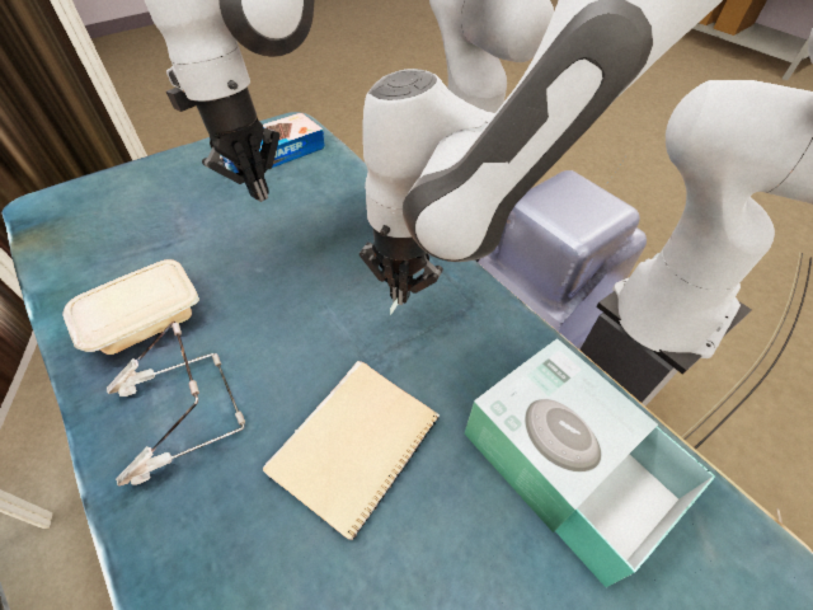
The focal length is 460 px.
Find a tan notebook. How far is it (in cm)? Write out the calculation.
Location: (342, 467)
Endpoints: (307, 505), (393, 383)
Size in the image = sqrt((393 - 307)^2 + (505 - 383)^2) = 149 px
Actual size ≈ 20.4 cm
Depth = focal length * actual size / size in the image = 460 * 20.4 / 149 = 63.0 cm
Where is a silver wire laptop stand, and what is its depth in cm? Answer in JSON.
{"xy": [139, 464], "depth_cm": 57.1}
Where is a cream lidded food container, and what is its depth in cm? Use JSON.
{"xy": [184, 311], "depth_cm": 74.9}
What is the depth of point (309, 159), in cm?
107.1
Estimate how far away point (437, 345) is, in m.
0.751
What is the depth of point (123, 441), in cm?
64.2
